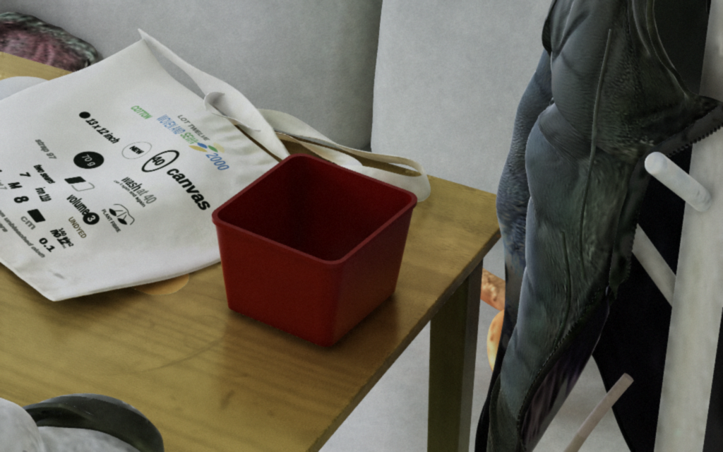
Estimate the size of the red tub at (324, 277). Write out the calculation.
Real span ≈ 17.5 cm
Opposite edges: (212, 212), (397, 280)
Span in the image = √((397 - 212)² + (280 - 212)²) = 197 px
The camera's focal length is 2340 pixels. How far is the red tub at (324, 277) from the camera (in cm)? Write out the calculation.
Distance from the camera = focal length × real span / span in the image = 2340 × 17.5 / 197 = 207.9 cm
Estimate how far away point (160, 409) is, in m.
1.874
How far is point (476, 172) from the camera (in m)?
3.085
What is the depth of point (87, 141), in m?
2.212
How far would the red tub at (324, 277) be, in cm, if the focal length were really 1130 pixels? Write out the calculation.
Distance from the camera = focal length × real span / span in the image = 1130 × 17.5 / 197 = 100.4 cm
